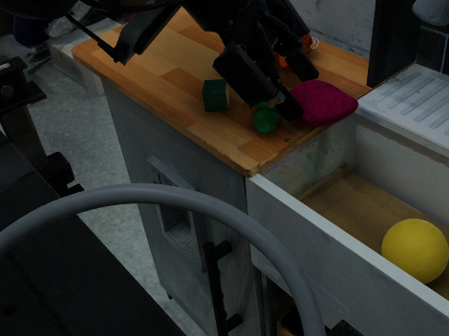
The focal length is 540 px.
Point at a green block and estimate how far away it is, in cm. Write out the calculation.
Location: (220, 101)
Opposite edges: (215, 79), (215, 111)
Size in the image = 111 - 79 = 32 px
True size ≈ 3.7 cm
Depth = focal length × true size / size in the image = 540 × 3.7 / 32 = 62.4 cm
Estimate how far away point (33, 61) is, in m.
2.017
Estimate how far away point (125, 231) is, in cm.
129.6
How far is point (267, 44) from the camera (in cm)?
53.2
